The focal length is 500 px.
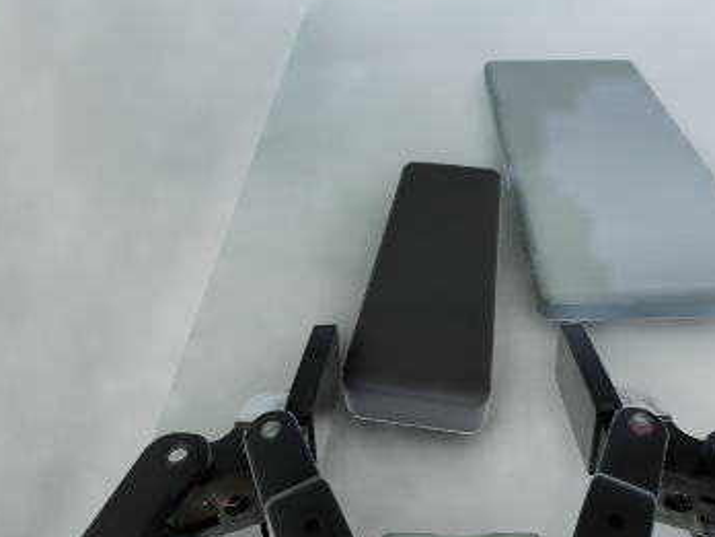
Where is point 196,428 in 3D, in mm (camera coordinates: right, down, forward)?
(-49, 48, 180)

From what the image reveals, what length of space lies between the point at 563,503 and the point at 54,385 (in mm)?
136

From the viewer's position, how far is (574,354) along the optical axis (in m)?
0.139

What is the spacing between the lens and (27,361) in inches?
4.87

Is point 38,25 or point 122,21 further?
point 122,21

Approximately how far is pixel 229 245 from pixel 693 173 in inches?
8.46

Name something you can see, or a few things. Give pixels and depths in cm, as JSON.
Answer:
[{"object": "large grey slab", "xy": [609, 159], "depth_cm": 22.2}, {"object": "black power bank", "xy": [409, 367], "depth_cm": 15.6}]

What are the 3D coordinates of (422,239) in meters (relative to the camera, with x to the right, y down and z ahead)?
(0.026, -0.012, 0.188)

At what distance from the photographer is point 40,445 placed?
13.0 cm

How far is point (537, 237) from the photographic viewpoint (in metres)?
0.196

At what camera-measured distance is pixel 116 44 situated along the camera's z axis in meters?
0.145

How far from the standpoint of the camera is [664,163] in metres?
0.217

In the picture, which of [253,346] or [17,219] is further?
[253,346]

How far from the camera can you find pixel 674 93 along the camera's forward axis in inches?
10.96

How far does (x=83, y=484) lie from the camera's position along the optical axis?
14.6cm

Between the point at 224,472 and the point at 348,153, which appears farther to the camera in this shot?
the point at 348,153

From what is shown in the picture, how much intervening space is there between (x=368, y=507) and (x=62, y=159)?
12.3 centimetres

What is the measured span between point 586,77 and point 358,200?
0.534 feet
